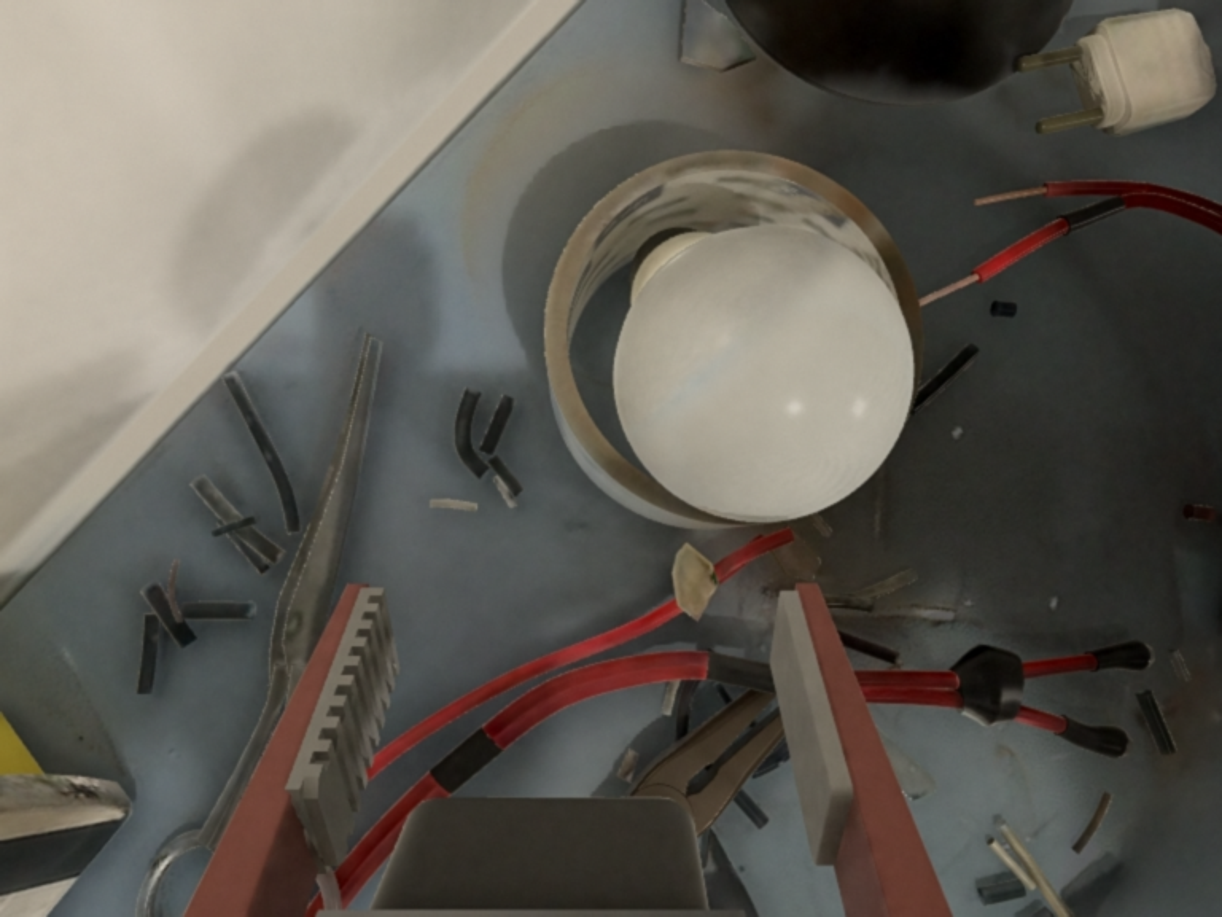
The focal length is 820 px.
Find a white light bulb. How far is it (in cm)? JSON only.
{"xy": [724, 397], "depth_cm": 14.0}
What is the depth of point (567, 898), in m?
0.055
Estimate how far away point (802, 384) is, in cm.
13.7
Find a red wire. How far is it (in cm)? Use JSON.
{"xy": [699, 570], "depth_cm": 21.1}
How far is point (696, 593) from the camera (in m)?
0.211
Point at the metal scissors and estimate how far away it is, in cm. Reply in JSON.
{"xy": [298, 612], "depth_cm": 21.1}
